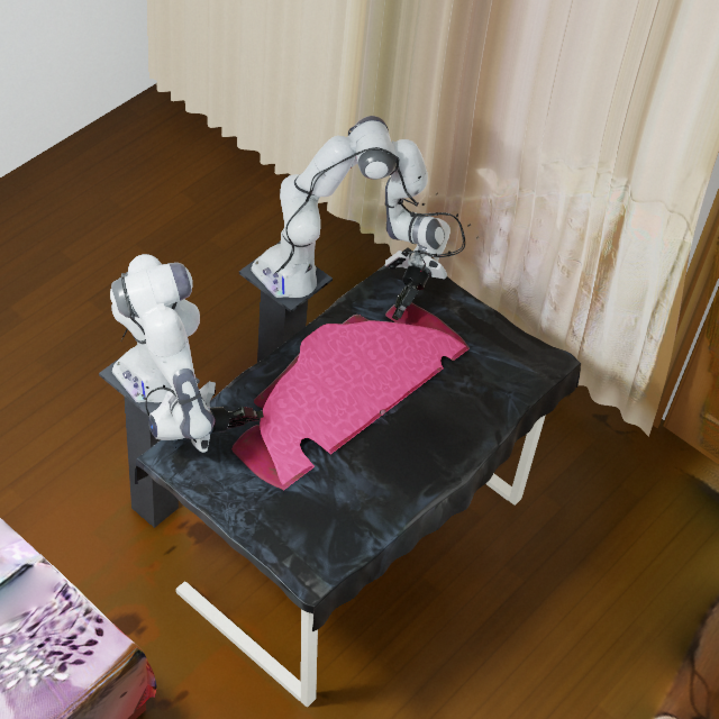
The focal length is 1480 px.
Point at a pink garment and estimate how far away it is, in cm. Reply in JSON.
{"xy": [335, 358], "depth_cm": 459.4}
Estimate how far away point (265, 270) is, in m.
4.797
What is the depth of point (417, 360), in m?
4.668
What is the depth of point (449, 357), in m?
4.703
